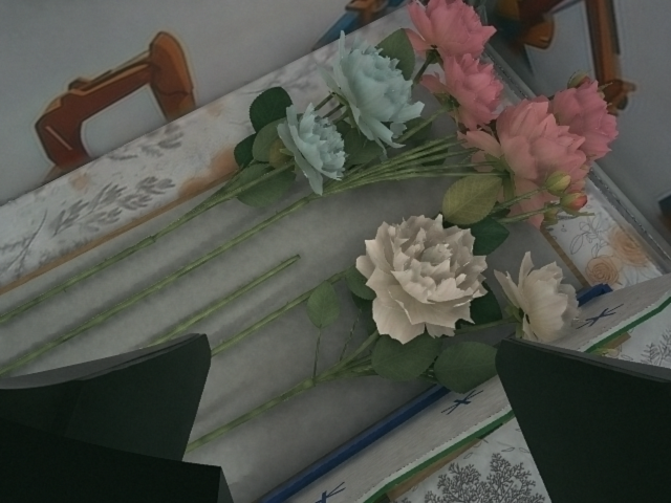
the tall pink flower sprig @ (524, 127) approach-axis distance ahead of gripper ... 20.4 cm
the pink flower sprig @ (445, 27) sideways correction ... 7.4 cm to the right
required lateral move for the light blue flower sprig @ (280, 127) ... Left
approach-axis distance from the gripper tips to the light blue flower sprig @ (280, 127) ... 20.4 cm
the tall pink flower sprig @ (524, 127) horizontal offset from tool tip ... 12.9 cm to the right
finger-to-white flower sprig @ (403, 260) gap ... 12.6 cm
